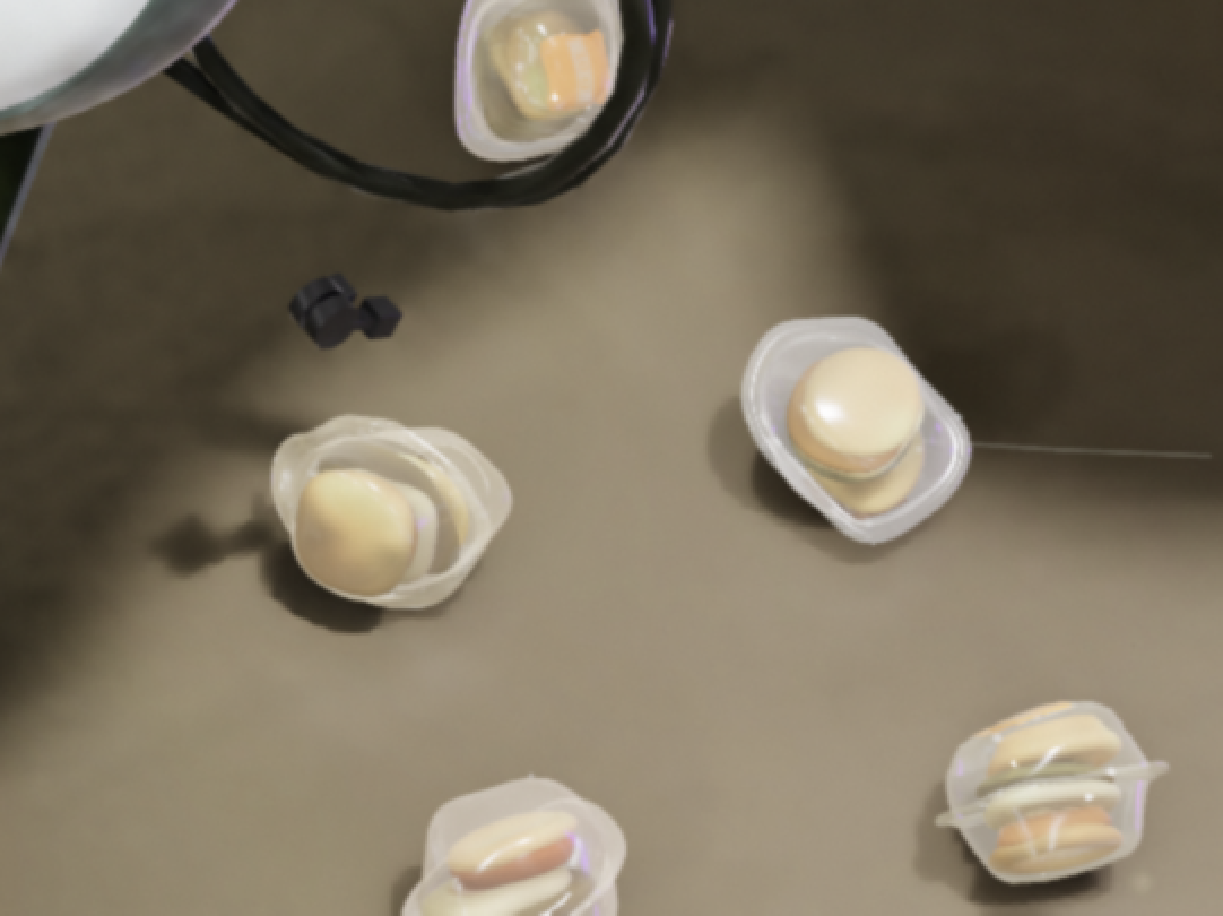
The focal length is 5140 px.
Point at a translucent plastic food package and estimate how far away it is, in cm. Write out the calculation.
Position in the image: (894, 451)
Edge pixels: (768, 331), (931, 513)
Span in pixels = √((931 − 768)² + (513 − 331)²) = 244 px
True span ≈ 4.9 cm
Distance from the camera = focal length × true span ÷ span in pixels = 5140 × 4.9 ÷ 244 = 103.2 cm
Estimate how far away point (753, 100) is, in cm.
111.2
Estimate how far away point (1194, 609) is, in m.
1.02
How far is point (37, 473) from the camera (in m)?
1.03
